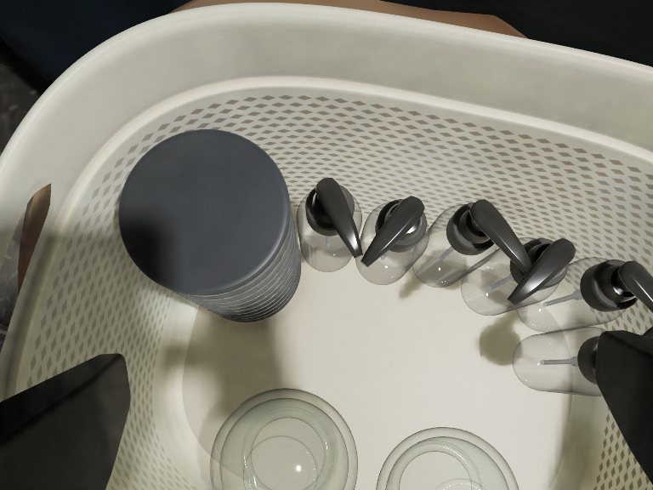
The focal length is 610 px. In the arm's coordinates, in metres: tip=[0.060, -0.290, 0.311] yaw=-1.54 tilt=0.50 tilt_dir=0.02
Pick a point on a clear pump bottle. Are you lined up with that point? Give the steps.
Clear pump bottle: pixel (332, 242)
Going straight down, the gripper lands at: (331, 368)
Gap right in the image ≈ 0.002 m
Gap up in the image ≈ 0.072 m
Image right, in the arm's axes = (cos(yaw), sin(yaw)) = (cos(-1.54), sin(-1.54)) = (0.031, -1.000)
Image up, in the arm's axes = (-sin(yaw), cos(yaw)) = (1.000, 0.031)
Move = gap right × image right + gap up × image up = 0.002 × (0.031, -1.000) + 0.072 × (1.000, 0.031) = (0.072, 0.000) m
Target = tip + move = (0.060, -0.290) + (0.072, 0.000) = (0.132, -0.290) m
Distance to move = √(0.072² + 0.000²) = 0.072 m
Lined up (within 0.02 m)? 0.072 ≥ 0.02, so no
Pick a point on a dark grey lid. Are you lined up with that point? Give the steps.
Dark grey lid: pixel (188, 184)
Going straight down, the gripper lands at: (331, 368)
Gap right in the image ≈ -0.064 m
Gap up in the image ≈ 0.086 m
Image right, in the arm's axes = (cos(yaw), sin(yaw)) = (cos(-1.54), sin(-1.54)) = (0.031, -1.000)
Image up, in the arm's axes = (-sin(yaw), cos(yaw)) = (1.000, 0.031)
Move = gap right × image right + gap up × image up = -0.064 × (0.031, -1.000) + 0.086 × (1.000, 0.031) = (0.084, 0.067) m
Target = tip + move = (0.060, -0.290) + (0.084, 0.067) = (0.144, -0.223) m
Distance to move = √(0.084² + 0.067²) = 0.107 m
Lined up (within 0.02 m)? 0.107 ≥ 0.02, so no
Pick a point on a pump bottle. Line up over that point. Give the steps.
Pump bottle: pixel (468, 243)
Going straight down, the gripper lands at: (331, 368)
Gap right in the image ≈ 0.075 m
Gap up in the image ≈ 0.064 m
Image right, in the arm's axes = (cos(yaw), sin(yaw)) = (cos(-1.54), sin(-1.54)) = (0.031, -1.000)
Image up, in the arm's axes = (-sin(yaw), cos(yaw)) = (1.000, 0.031)
Move = gap right × image right + gap up × image up = 0.075 × (0.031, -1.000) + 0.064 × (1.000, 0.031) = (0.066, -0.073) m
Target = tip + move = (0.060, -0.290) + (0.066, -0.073) = (0.126, -0.363) m
Distance to move = √(0.066² + (-0.073)²) = 0.098 m
Already lined up (within 0.02 m)? 0.098 ≥ 0.02, so no
